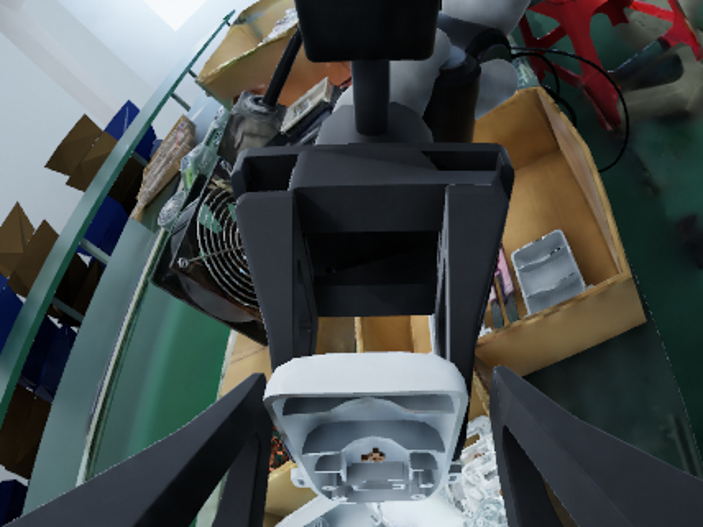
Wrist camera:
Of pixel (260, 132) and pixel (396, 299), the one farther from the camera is pixel (260, 132).
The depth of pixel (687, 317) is 87cm.
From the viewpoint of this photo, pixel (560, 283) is 30cm away.
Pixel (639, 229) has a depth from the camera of 107cm.
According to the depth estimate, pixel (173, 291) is 36cm from the camera.
